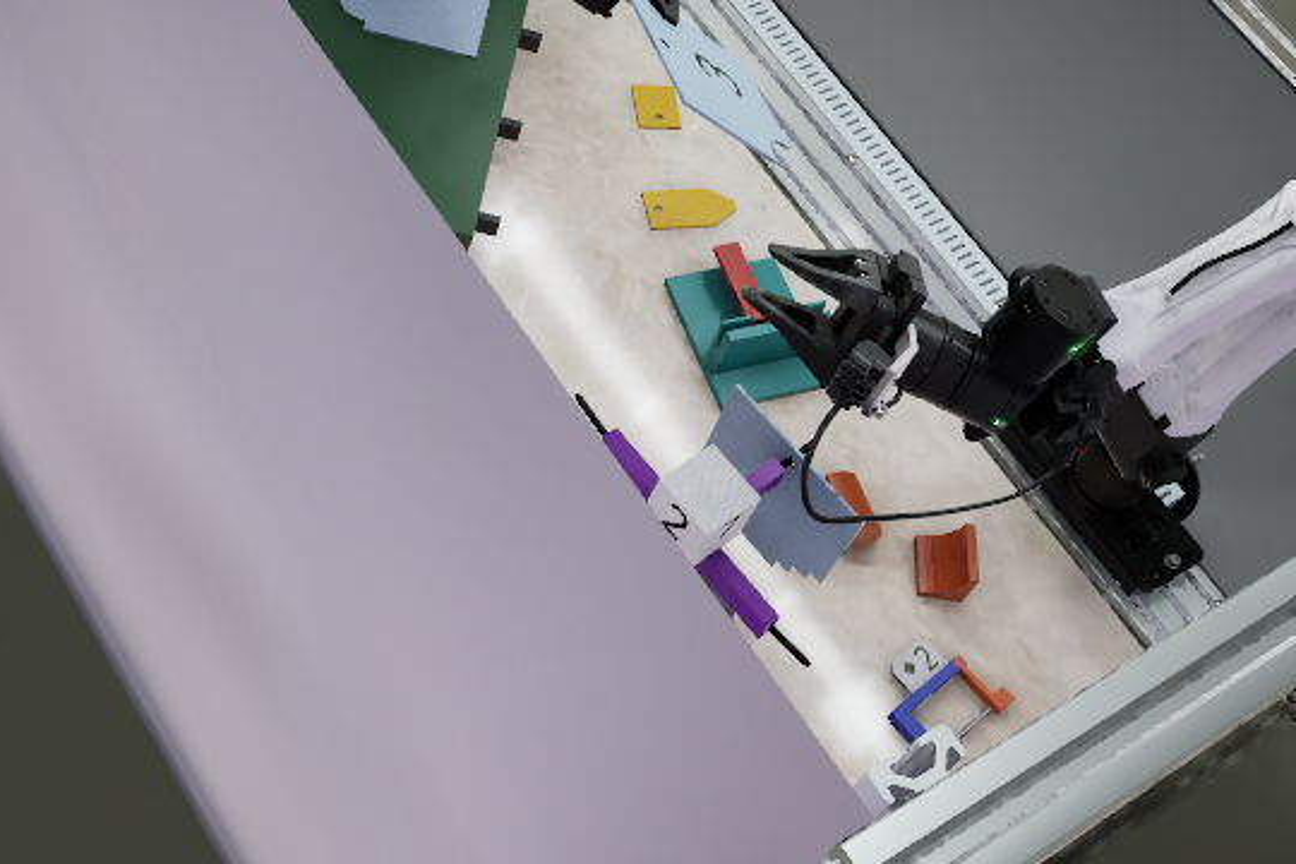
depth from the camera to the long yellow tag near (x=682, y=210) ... 1.7 meters
